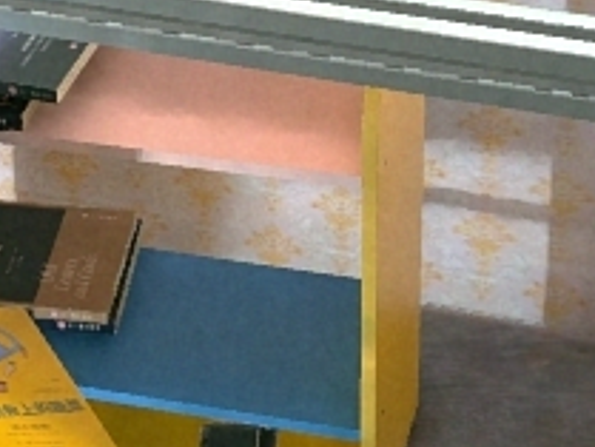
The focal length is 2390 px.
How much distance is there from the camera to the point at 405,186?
1.989 metres

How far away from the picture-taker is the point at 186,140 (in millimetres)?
1886

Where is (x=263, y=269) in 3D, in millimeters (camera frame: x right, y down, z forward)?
(-31, 42, 2179)

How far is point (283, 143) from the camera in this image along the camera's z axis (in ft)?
6.172

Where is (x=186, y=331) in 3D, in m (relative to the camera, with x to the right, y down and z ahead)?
(-0.098, 0.096, 2.109)

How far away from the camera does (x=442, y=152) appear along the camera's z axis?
2.252 m

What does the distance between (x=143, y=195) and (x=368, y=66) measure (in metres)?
1.459

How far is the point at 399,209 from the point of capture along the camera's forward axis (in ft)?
6.481

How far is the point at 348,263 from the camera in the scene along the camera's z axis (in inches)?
93.13

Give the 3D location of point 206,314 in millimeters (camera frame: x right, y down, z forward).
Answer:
(-81, 81, 2128)

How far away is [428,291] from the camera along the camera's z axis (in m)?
2.357

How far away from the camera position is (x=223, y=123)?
1.904m

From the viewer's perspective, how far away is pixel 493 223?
7.494 feet
